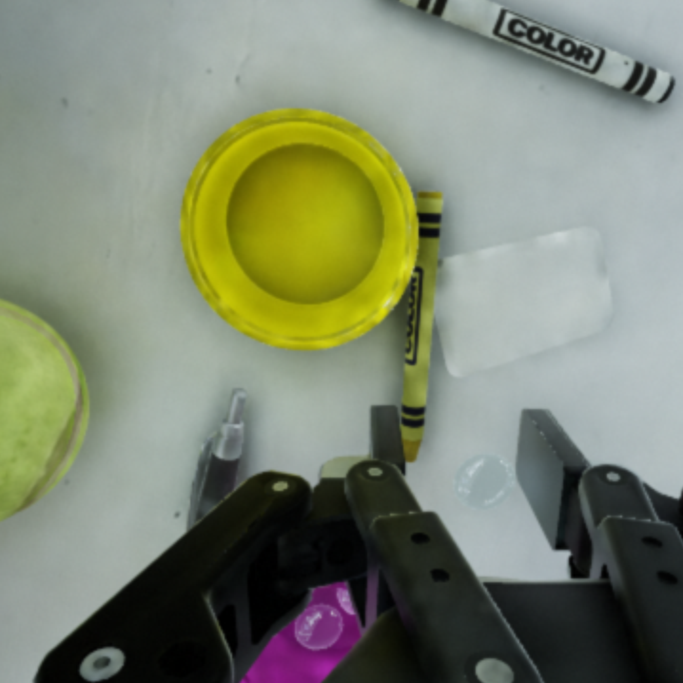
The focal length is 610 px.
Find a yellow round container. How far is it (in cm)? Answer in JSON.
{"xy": [314, 278], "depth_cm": 18.4}
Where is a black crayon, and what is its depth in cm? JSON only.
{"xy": [643, 78], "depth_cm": 16.9}
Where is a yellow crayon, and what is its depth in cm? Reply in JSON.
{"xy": [429, 200], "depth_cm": 17.6}
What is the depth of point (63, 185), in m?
0.18
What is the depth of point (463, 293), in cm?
19.1
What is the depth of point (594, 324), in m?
0.20
